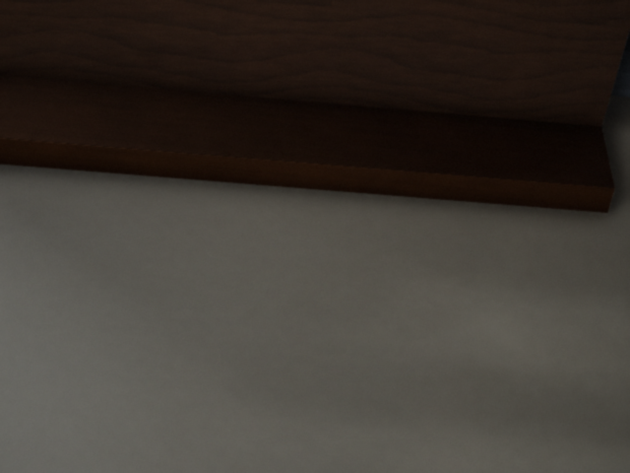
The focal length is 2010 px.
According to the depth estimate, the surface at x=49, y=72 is 18.5 inches from the camera.
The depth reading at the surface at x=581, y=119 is 19.1 inches.
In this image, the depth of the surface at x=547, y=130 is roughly 19.0 inches.
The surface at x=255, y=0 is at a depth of 18.0 inches.
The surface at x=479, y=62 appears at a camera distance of 18.6 inches.
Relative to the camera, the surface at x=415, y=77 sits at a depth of 18.7 inches.
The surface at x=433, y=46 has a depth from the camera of 18.4 inches.
